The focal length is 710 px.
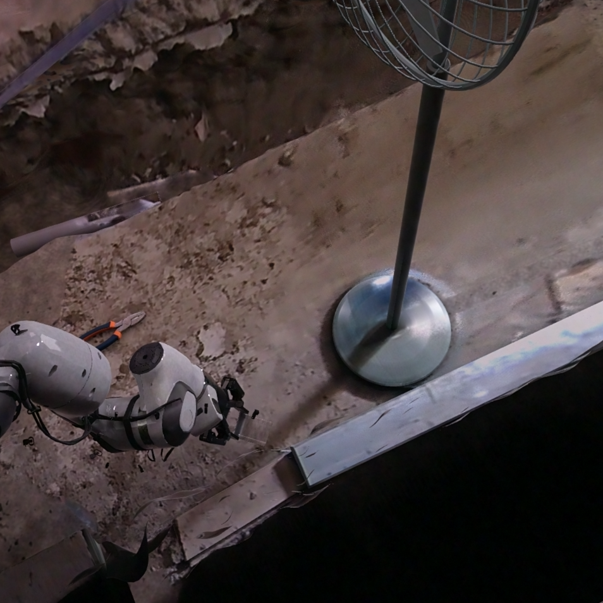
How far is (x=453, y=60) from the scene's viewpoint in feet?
8.455

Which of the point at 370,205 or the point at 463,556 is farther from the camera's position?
the point at 370,205

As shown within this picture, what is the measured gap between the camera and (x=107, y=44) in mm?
2215

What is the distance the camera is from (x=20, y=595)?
3.187 feet

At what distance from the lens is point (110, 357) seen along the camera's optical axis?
168.5cm

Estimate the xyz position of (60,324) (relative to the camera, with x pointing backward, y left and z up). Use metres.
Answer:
(-1.726, 0.589, -0.056)

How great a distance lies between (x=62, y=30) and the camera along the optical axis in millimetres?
2101

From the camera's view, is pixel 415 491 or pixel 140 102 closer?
pixel 415 491

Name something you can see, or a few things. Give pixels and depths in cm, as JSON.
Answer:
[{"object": "long purple strip", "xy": [62, 47], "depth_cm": 208.3}]

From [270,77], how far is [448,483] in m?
1.696

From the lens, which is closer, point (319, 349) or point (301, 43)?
point (319, 349)

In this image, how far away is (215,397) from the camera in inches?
52.18

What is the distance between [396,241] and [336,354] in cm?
33.3

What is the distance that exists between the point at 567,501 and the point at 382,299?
0.588 meters

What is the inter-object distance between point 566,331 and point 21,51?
67.87 inches

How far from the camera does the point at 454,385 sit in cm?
157.0

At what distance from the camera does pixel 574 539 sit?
147.2 centimetres

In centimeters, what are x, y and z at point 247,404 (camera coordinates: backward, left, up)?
(-162.1, 12.4, -23.7)
